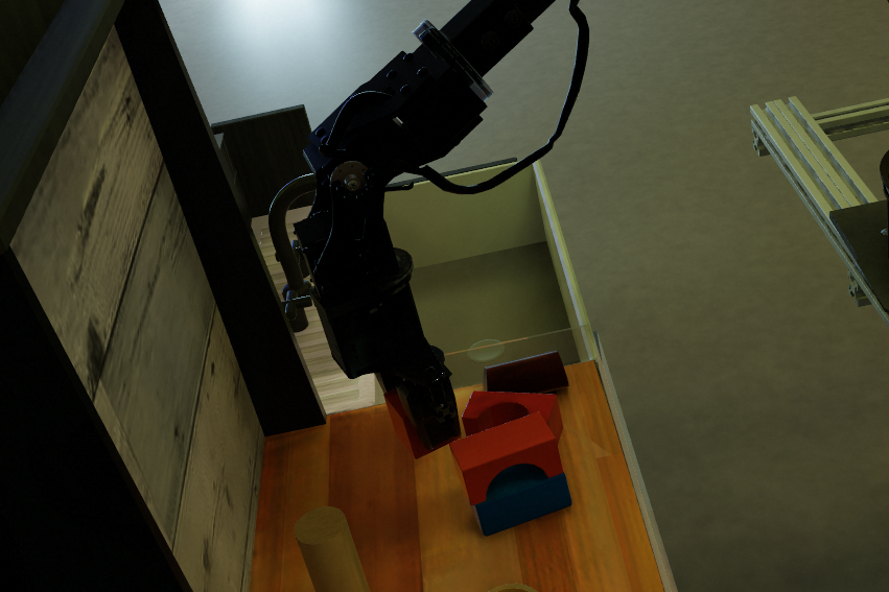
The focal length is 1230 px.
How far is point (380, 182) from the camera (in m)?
0.599
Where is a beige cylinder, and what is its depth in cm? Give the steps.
Location: (329, 558)
Opposite edges: (314, 588), (363, 572)
Apparent span = √((363 − 314)² + (588 − 572)²) = 52 px
True span ≈ 2.8 cm
Distance = focal length × true span ÷ apparent span = 1230 × 2.8 ÷ 52 = 66.2 cm
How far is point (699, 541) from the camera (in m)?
1.461
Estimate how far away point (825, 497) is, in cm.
148.0
